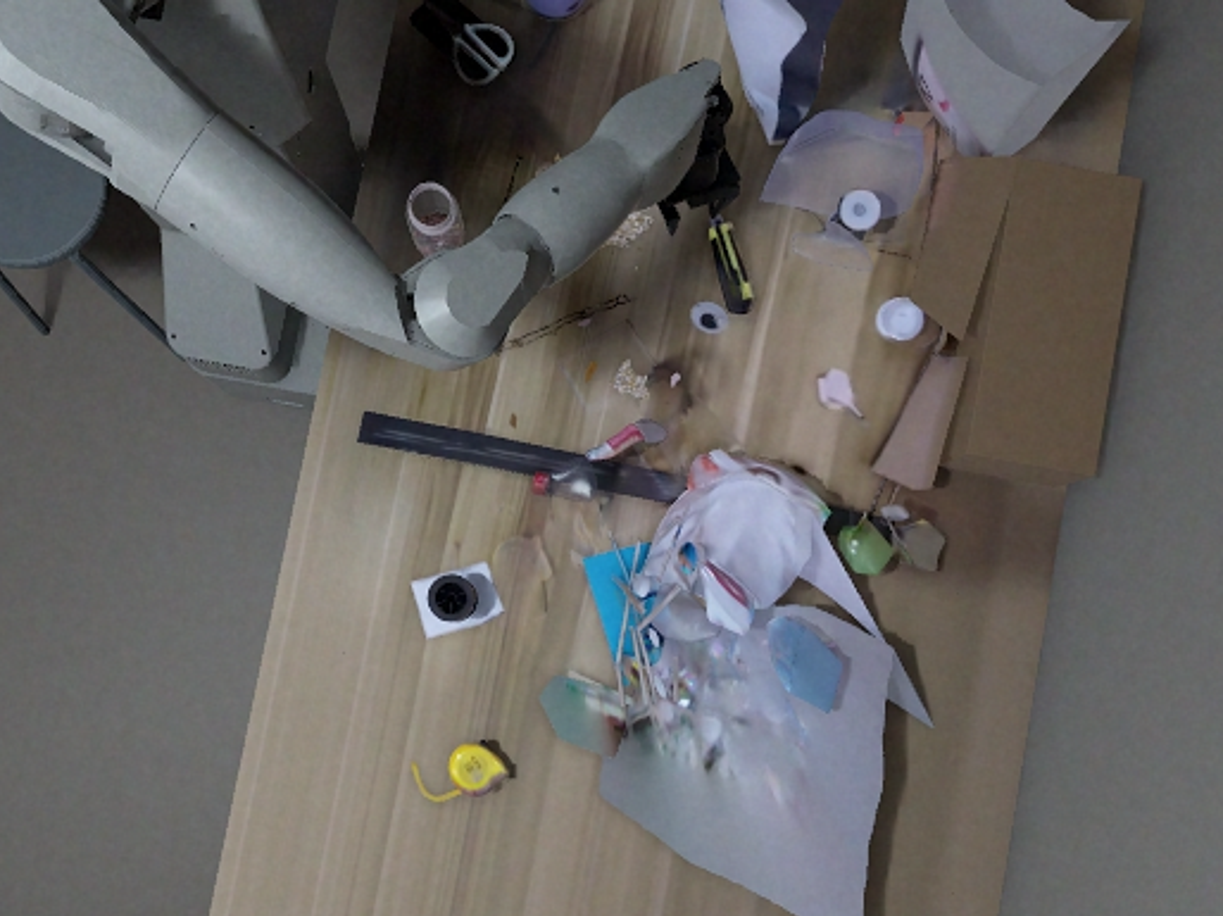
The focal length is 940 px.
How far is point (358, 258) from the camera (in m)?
0.911
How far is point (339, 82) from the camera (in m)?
2.231
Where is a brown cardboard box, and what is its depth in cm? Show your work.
Location: (1040, 403)
Edge pixels: (983, 472), (1044, 161)
Size in the image = √((1044 - 983)² + (472 - 161)²) = 317 px
Real size ≈ 44.0 cm
Depth = focal length × real size / size in the image = 940 × 44.0 / 317 = 130.5 cm
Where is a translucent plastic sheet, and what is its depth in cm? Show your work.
Location: (857, 146)
Edge pixels: (783, 151), (920, 179)
Size in the image = √((920 - 783)² + (179 - 151)²) = 140 px
Real size ≈ 20.9 cm
Depth = focal length × real size / size in the image = 940 × 20.9 / 140 = 140.3 cm
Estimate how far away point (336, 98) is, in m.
1.391
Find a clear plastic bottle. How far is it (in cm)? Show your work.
Location: (579, 484)
Edge pixels: (559, 496), (651, 419)
Size in the image = √((651 - 559)² + (496 - 419)²) = 120 px
Real size ≈ 17.3 cm
Depth = focal length × real size / size in the image = 940 × 17.3 / 120 = 135.5 cm
